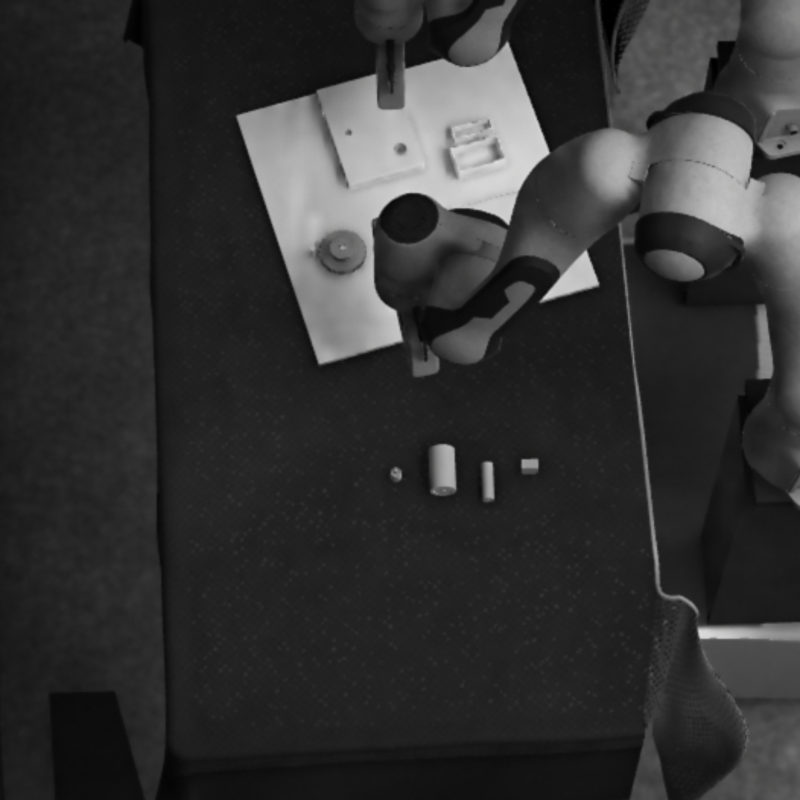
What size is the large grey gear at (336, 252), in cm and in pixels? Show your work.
Actual size ≈ 6.3 cm
Edges: (317, 252), (366, 252)
Size in pixels = 366 - 317 = 49 px
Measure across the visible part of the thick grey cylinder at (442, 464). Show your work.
Actual size ≈ 6.5 cm
Edges: (442, 444), (442, 495)
Size in pixels = 495 - 444 = 51 px
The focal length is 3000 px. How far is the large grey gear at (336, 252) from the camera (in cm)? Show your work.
Distance from the camera = focal length × actual size / size in pixels = 3000 × 6.3 / 49 = 385.7 cm
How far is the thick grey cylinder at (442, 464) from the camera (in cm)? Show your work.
Distance from the camera = focal length × actual size / size in pixels = 3000 × 6.5 / 51 = 382.4 cm
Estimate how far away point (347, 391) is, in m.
3.876
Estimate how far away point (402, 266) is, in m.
3.588
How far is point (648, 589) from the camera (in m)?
3.765
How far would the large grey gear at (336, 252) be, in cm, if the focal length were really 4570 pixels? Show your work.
Distance from the camera = focal length × actual size / size in pixels = 4570 × 6.3 / 49 = 587.6 cm
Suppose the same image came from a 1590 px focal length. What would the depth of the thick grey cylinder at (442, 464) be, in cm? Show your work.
Distance from the camera = focal length × actual size / size in pixels = 1590 × 6.5 / 51 = 202.6 cm
